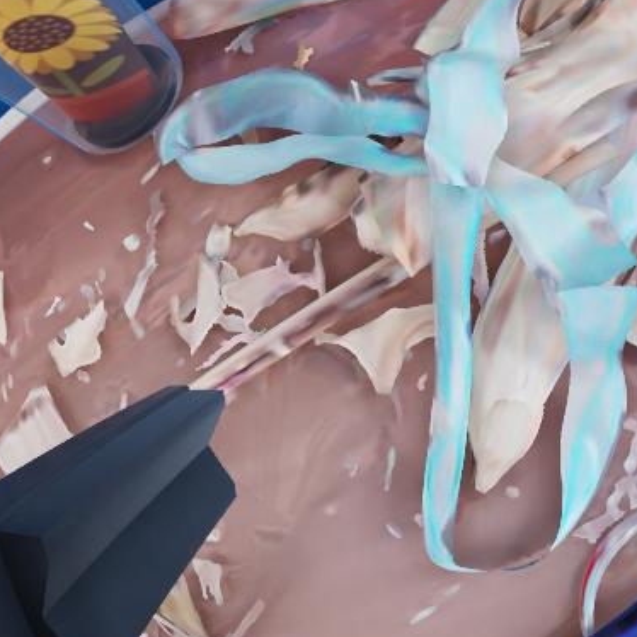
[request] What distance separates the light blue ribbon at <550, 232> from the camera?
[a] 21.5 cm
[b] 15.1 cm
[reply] [b]
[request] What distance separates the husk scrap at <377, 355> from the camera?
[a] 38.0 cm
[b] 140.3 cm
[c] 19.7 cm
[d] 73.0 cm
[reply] [c]
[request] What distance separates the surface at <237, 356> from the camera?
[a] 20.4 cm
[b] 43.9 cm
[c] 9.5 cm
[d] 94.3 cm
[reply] [a]
